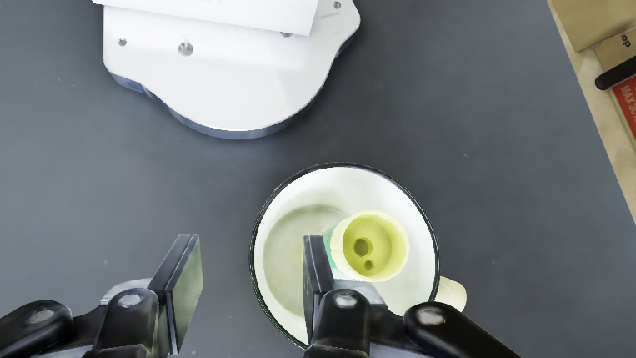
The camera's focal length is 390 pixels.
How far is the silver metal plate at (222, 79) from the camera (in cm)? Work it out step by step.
Physical span ≈ 17.4 cm
Edge pixels: (120, 84), (355, 33)
Span in pixels = √((355 - 120)² + (84 - 33)²) = 240 px
Distance from the camera = focal length · physical span / span in pixels = 390 · 17.4 / 240 = 28.3 cm
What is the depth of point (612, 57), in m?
1.16
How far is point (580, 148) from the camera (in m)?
0.31
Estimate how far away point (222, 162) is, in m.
0.28
